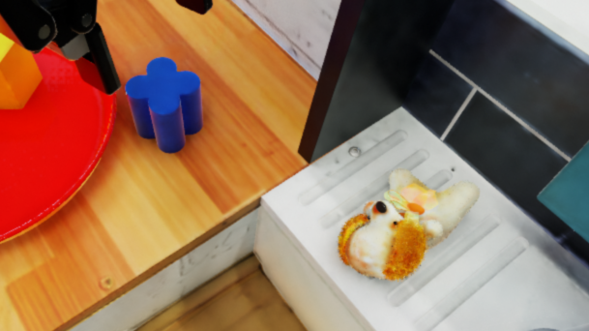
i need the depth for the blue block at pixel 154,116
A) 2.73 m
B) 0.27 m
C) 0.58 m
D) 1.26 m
B)

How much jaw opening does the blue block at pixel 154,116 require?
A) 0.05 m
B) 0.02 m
A)

